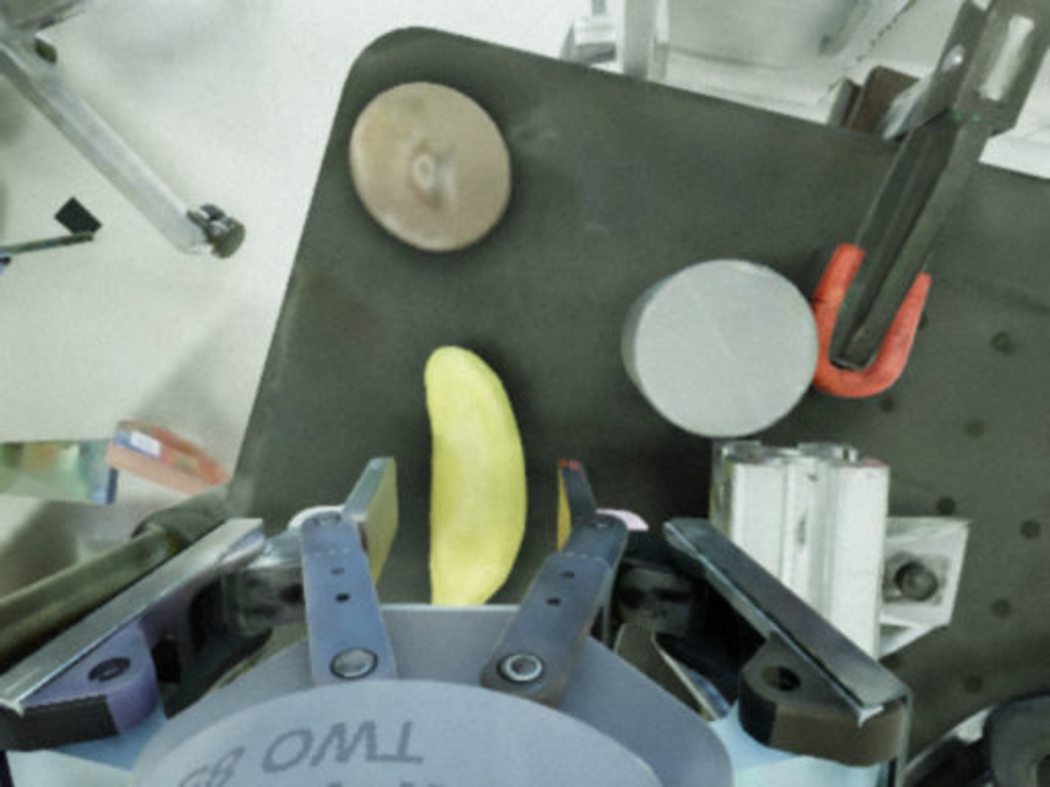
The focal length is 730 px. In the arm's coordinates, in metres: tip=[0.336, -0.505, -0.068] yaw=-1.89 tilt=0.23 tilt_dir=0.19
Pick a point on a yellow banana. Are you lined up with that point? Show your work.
Yellow banana: pixel (460, 513)
Going straight down, the gripper lands at: (487, 477)
Offset right in the picture ≈ -0.009 m
Offset up in the picture ≈ -0.010 m
Picture right, in the arm's axes = (cos(yaw), sin(yaw)) = (cos(-1.89), sin(-1.89)) = (-0.314, -0.949)
Picture up, in the arm's axes = (-sin(yaw), cos(yaw)) = (0.949, -0.314)
Move = offset right * picture right + offset up * picture up = -0.009 * (-0.314, -0.949) + (-0.010) * (0.949, -0.314) = (-0.007, 0.012) m
Goal = tip + move = (0.336, -0.505) + (-0.007, 0.012) = (0.329, -0.493) m
Length of the move = sqrt((-0.007)^2 + 0.012^2) = 0.014 m
Lined up (within 0.02 m)? 0.014 < 0.02, so yes
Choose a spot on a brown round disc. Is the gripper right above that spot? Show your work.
Brown round disc: pixel (439, 144)
Going straight down, the gripper lands at: (487, 477)
Offset right in the picture ≈ -0.020 m
Offset up in the picture ≈ 0.104 m
Picture right, in the arm's axes = (cos(yaw), sin(yaw)) = (cos(-1.89), sin(-1.89)) = (-0.314, -0.949)
Picture up, in the arm's axes = (-sin(yaw), cos(yaw)) = (0.949, -0.314)
Move = offset right * picture right + offset up * picture up = -0.020 * (-0.314, -0.949) + 0.104 * (0.949, -0.314) = (0.105, -0.014) m
Goal = tip + move = (0.336, -0.505) + (0.105, -0.014) = (0.441, -0.519) m
Length of the move = sqrt(0.105^2 + (-0.014)^2) = 0.106 m
Lined up (within 0.02 m)? 0.106 >= 0.02, so no
